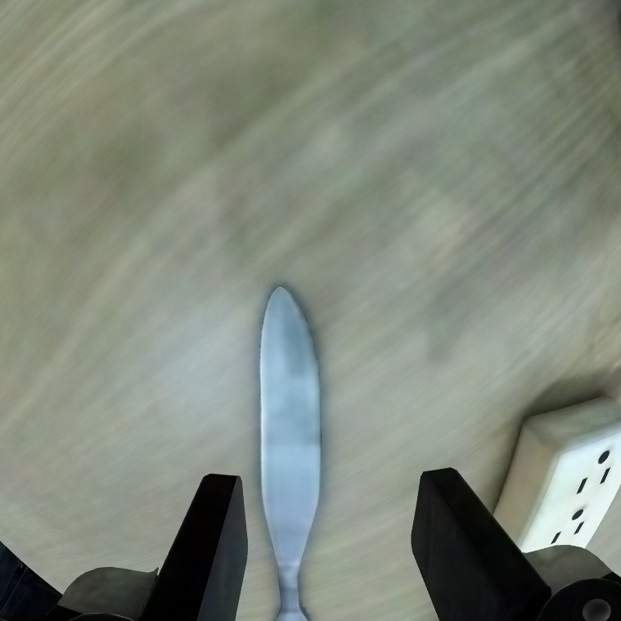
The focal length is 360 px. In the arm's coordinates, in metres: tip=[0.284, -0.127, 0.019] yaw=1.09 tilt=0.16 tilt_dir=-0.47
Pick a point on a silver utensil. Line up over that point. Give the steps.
Silver utensil: pixel (290, 484)
Spot straight below the gripper: (320, 407)
Offset right in the picture ≈ -0.009 m
Offset up in the picture ≈ -0.032 m
Picture right, in the arm's axes = (cos(yaw), sin(yaw)) = (cos(1.09), sin(1.09)) = (0.462, 0.887)
Picture up, in the arm's axes = (-sin(yaw), cos(yaw)) = (-0.887, 0.462)
Move = offset right × picture right + offset up × picture up = -0.009 × (0.462, 0.887) + (-0.032) × (-0.887, 0.462) = (0.024, -0.023) m
Goal = tip + move = (0.284, -0.127) + (0.024, -0.023) = (0.308, -0.150) m
Distance to move = √(0.024² + (-0.023)²) = 0.033 m
Lined up to begin with (within 0.02 m)? 0.033 ≥ 0.02, so no
